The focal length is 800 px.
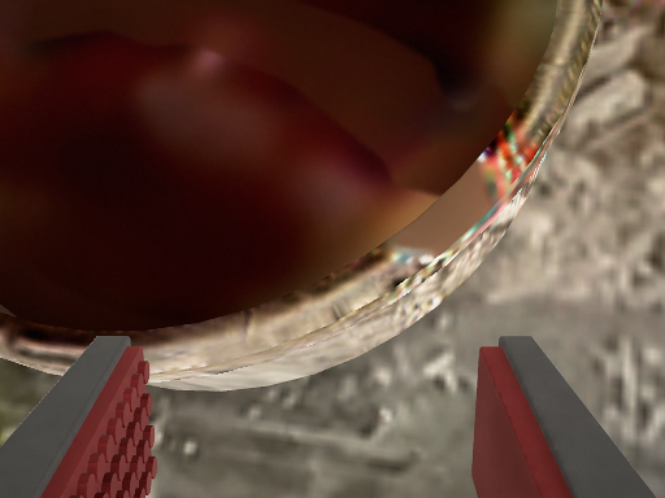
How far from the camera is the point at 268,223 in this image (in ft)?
0.60

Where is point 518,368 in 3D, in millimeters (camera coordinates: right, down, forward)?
(24, 15, 103)

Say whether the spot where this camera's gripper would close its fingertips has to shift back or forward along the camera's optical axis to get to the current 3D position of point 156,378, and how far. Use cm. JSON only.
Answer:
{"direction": "forward", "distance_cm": 3.8}

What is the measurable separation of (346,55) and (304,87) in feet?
0.04

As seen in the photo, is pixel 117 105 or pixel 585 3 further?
pixel 117 105

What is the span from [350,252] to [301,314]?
1.31 inches

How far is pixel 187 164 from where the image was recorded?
19.5 cm

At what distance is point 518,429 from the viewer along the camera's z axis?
3.57 inches

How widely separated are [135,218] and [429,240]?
8.0 cm

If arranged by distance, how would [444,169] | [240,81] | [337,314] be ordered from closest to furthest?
[337,314] < [444,169] < [240,81]

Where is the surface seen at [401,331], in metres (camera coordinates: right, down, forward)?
(0.017, 0.020, 0.192)

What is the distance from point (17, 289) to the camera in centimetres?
19.4

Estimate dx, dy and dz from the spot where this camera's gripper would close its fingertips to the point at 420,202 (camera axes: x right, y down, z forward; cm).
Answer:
(2.2, -3.4, 6.2)

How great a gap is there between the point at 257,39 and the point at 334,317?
9.2 centimetres

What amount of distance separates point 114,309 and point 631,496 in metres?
0.13

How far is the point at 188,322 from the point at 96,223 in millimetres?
38

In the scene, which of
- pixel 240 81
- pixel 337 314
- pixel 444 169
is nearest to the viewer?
pixel 337 314

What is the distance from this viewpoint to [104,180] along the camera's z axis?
0.656 feet

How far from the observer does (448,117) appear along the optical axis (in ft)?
0.61

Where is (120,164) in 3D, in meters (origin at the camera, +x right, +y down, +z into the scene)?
(-0.053, -0.021, 0.201)

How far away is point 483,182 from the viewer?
0.492 feet

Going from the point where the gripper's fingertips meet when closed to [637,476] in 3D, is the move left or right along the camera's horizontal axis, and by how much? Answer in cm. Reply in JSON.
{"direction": "right", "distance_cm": 3.3}

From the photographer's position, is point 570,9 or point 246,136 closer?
point 570,9

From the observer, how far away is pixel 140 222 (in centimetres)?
19.2

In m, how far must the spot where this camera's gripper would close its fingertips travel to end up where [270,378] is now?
0.07

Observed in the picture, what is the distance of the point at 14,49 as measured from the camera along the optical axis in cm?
22.9
